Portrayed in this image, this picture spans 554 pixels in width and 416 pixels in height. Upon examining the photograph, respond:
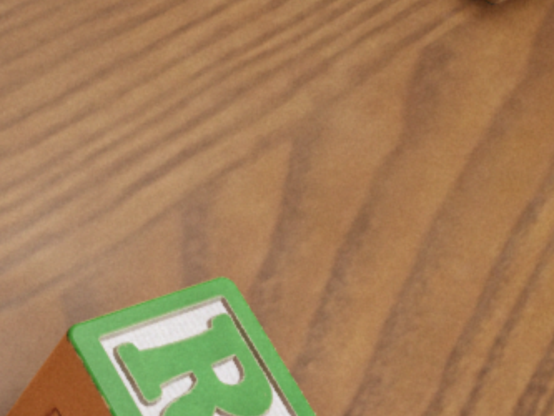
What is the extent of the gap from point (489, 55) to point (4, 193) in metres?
0.127

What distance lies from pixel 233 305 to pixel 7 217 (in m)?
0.049

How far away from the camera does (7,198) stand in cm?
25.5

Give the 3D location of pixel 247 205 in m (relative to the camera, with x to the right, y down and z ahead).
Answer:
(-0.005, 0.000, 0.279)

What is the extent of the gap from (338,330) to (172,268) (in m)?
0.032

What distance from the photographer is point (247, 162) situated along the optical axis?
11.24 inches

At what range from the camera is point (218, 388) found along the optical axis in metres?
0.214

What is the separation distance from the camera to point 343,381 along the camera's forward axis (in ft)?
0.874

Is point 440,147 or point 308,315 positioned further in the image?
point 440,147

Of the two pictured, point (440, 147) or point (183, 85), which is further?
point (440, 147)

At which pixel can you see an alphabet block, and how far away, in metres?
(125, 390), 0.206 metres

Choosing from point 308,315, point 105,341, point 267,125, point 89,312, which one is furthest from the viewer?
point 267,125

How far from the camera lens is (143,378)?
0.685 feet

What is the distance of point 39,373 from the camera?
0.706 ft

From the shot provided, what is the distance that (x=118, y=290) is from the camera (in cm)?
25.5

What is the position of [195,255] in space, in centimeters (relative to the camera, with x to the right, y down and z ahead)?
(-1.4, 0.8, 26.7)

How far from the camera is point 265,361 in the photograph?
0.220m
